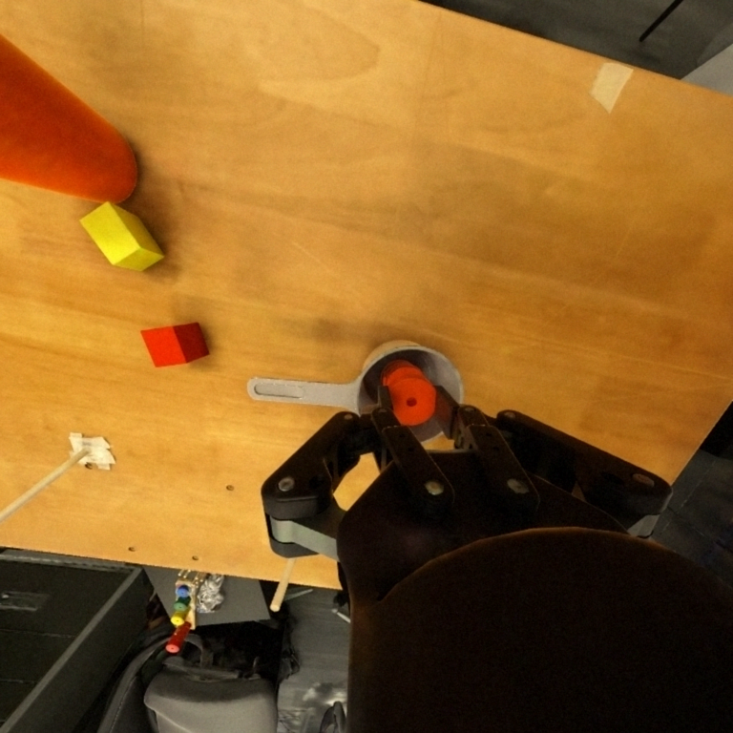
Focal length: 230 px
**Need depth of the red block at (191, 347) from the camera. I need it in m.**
0.206

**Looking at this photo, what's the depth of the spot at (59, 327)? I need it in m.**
0.221

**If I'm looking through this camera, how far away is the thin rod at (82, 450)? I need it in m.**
0.251

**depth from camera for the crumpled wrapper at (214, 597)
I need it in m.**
0.657

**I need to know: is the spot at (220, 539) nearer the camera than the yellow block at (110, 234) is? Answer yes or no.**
No.

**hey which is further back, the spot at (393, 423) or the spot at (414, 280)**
spot at (414, 280)

